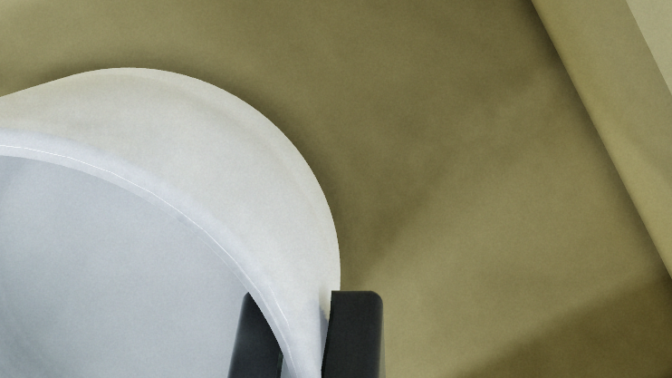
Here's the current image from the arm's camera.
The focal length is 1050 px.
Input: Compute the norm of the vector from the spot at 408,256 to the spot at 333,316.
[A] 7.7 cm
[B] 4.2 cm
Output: A
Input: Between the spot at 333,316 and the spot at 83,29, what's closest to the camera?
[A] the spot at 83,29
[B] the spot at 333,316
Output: B
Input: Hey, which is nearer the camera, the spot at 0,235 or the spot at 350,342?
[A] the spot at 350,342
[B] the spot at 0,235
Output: A
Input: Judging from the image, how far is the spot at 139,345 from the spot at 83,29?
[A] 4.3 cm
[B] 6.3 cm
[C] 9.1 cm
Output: B
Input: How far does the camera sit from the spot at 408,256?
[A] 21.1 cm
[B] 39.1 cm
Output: A
